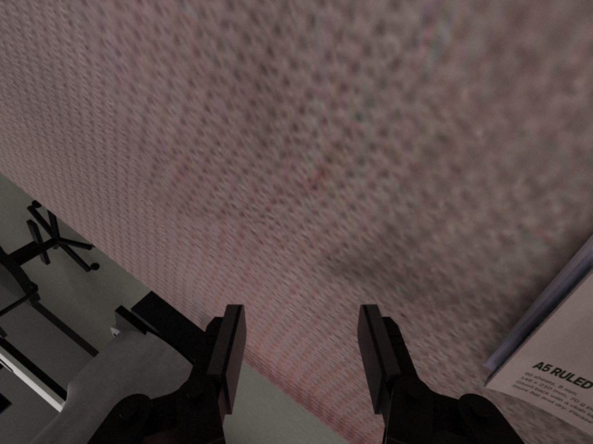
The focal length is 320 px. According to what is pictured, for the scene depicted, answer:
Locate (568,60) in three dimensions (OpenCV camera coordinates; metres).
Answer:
(0.076, -0.045, 0.090)

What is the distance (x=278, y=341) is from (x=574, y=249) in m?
0.198

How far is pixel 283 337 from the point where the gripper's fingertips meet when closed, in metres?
0.113

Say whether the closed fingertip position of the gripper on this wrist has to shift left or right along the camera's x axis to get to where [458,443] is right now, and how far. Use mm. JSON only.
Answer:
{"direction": "right", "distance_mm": 46}

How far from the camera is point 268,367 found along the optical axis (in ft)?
0.948

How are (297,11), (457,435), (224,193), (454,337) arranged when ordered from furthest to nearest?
(224,193)
(454,337)
(297,11)
(457,435)

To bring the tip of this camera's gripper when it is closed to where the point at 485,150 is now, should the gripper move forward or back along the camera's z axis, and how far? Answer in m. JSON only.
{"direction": "back", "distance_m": 0.032}

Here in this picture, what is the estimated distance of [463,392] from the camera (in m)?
0.184

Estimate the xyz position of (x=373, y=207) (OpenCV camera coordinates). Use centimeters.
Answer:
(3.5, -0.6, 14.6)

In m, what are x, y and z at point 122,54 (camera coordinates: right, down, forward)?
(-0.091, -0.087, 0.168)

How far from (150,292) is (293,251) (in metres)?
0.295

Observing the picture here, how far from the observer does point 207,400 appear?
0.326 ft

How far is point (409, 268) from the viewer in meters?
0.154

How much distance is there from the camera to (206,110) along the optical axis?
161 millimetres

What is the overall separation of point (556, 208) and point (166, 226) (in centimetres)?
22.7

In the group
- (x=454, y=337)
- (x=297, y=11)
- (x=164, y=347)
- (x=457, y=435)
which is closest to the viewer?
(x=457, y=435)

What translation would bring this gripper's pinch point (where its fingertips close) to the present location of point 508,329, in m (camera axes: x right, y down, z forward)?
(0.094, 0.003, 0.003)

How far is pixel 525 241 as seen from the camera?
4.79 inches

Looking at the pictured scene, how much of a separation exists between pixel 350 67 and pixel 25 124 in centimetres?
27.6

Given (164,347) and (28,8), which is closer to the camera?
(28,8)

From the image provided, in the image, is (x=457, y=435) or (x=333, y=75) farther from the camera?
(x=333, y=75)

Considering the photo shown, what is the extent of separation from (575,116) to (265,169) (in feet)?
0.394

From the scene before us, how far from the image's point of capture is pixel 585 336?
0.393 ft

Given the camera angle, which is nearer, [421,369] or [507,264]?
[507,264]

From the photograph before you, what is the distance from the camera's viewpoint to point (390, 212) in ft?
0.469

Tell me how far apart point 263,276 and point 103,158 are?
0.470 feet

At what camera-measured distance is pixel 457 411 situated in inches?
3.85
